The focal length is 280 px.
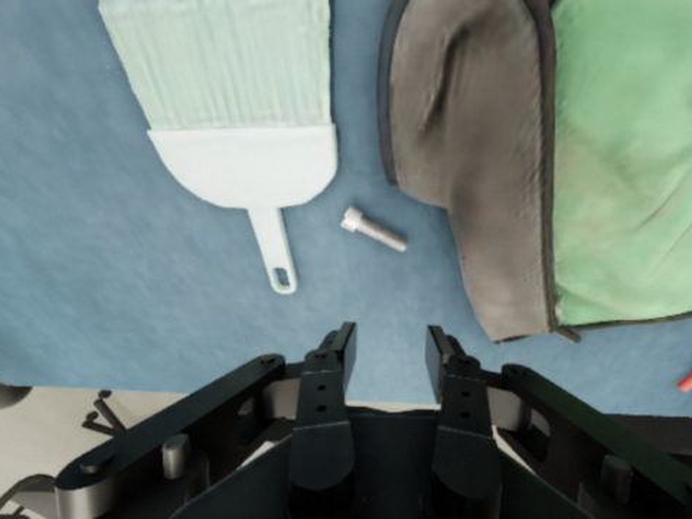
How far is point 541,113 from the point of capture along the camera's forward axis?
0.416 feet

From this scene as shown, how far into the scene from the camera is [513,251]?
0.532ft

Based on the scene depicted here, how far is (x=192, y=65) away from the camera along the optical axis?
168 millimetres

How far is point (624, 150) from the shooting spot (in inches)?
5.30

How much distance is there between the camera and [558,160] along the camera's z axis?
0.485 ft

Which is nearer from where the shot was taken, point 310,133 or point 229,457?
point 229,457

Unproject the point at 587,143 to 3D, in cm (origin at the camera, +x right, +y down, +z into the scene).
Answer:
(13.6, -6.5, 13.9)

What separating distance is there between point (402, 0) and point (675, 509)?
0.192m

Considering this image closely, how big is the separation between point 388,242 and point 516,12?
13.7cm

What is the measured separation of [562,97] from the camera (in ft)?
0.430

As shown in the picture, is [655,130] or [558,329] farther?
[558,329]

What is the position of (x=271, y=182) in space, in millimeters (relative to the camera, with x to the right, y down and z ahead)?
(-46, -51, 193)

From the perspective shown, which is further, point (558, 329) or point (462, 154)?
point (558, 329)

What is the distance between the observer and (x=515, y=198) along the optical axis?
14.6cm

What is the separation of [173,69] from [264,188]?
76 millimetres

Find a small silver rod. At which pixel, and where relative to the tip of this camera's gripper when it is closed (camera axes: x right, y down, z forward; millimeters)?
(387,237), offset (6, -61, 52)

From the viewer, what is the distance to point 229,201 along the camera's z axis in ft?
0.679

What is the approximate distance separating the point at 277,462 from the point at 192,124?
192 mm

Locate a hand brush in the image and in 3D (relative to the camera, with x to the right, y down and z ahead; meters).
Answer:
(240, 74), at (-0.057, -0.103, 0.165)
